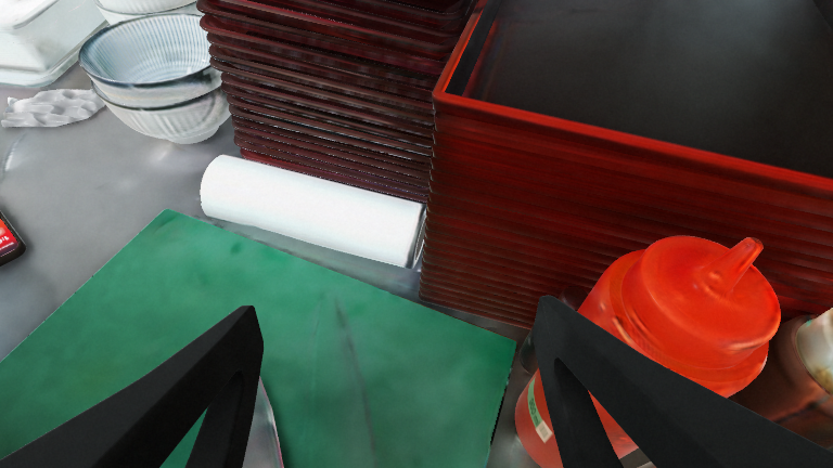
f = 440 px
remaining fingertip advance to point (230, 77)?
about 14.7 inches
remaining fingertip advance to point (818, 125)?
about 7.1 inches
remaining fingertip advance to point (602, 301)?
about 3.1 inches
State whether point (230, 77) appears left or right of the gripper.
left
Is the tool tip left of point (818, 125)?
yes
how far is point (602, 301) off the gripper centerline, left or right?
right by 3.9 inches
